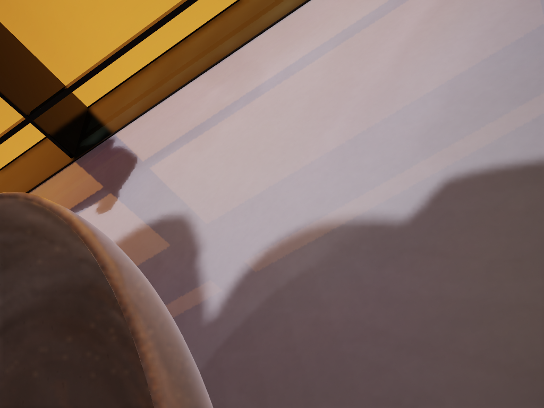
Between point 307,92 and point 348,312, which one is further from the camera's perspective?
point 307,92

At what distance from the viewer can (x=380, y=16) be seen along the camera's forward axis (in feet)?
1.250

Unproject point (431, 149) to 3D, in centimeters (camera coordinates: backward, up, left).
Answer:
(-25.9, 2.9, -8.6)

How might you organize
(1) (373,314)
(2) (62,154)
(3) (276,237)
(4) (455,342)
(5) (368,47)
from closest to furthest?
(4) (455,342) < (1) (373,314) < (3) (276,237) < (5) (368,47) < (2) (62,154)

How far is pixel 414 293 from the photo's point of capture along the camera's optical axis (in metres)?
0.209

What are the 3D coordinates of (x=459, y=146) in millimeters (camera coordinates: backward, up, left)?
(-249, 30, -97)

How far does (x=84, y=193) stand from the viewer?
0.473 metres

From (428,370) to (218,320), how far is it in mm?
119

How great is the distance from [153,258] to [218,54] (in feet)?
0.885

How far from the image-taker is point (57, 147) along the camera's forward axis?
614 mm

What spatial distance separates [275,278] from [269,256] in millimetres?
17

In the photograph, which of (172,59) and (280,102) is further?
(172,59)

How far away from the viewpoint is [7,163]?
0.686 meters

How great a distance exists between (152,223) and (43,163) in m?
0.313

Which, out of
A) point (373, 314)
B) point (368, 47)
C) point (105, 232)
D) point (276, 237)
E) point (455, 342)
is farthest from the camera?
point (105, 232)

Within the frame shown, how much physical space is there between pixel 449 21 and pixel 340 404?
0.850ft

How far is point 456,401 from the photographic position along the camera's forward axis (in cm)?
17.3

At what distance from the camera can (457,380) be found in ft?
0.581

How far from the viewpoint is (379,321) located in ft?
0.689

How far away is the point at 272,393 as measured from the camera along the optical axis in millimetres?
216

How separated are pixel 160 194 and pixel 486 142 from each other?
24.8 cm

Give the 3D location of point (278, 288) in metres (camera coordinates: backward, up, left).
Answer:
(-0.255, -0.045, -0.003)

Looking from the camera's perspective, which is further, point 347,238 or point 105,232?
point 105,232
